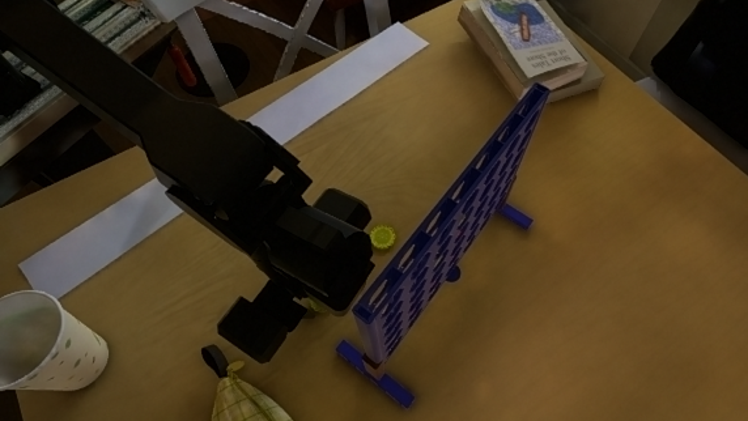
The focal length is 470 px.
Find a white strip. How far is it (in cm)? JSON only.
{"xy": [141, 209], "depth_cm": 61.7}
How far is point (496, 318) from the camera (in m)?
0.559
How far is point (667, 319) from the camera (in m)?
0.564
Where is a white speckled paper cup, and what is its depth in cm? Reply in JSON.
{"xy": [35, 343], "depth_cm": 49.7}
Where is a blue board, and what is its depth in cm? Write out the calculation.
Pixel: (511, 148)
Opposite edges: (367, 377), (538, 121)
Size in the image = sqrt((538 - 367)^2 + (377 - 121)^2) = 308 px
True size ≈ 30.8 cm
Depth = focal length * true size / size in the image = 470 * 30.8 / 308 = 47.0 cm
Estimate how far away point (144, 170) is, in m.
0.649
